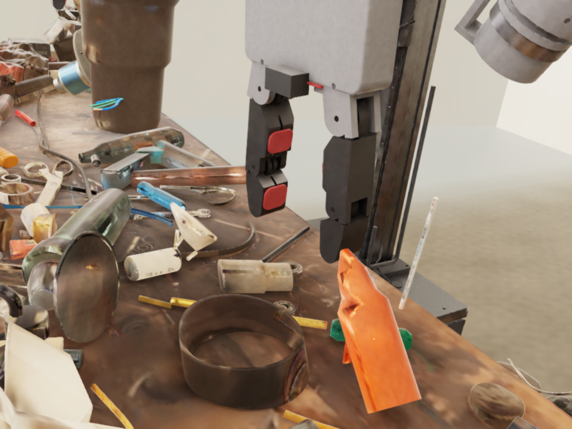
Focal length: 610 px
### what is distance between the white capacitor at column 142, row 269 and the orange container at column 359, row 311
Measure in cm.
approx 26.7 cm

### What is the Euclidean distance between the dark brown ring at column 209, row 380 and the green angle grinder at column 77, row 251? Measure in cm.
I'd say 16.8 cm.

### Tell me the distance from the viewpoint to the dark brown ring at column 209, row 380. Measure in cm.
51.6 cm from the camera.

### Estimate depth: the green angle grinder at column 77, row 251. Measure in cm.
Somewhere near 55.0 cm.

